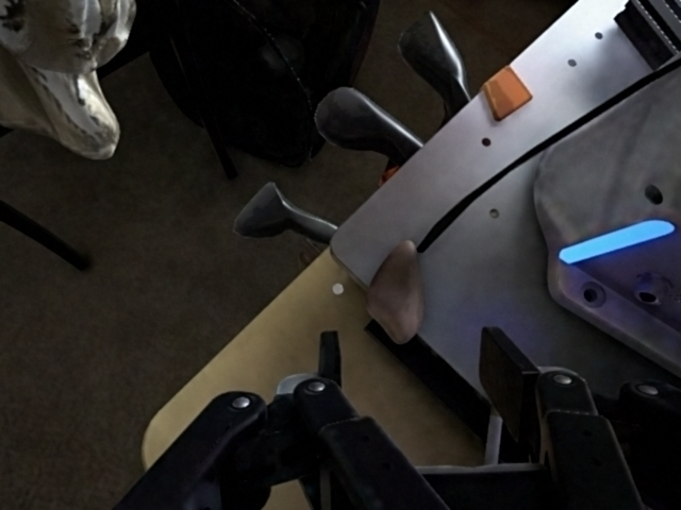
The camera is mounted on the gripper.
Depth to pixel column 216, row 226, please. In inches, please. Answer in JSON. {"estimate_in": 43.3}
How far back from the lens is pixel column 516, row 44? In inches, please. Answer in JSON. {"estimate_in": 51.2}
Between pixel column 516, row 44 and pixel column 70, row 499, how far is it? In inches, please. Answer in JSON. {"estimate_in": 61.3}
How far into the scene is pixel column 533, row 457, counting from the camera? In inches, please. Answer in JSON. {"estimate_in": 4.9}
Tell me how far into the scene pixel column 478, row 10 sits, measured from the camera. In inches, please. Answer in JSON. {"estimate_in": 52.1}
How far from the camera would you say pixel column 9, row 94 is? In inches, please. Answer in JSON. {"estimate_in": 22.2}
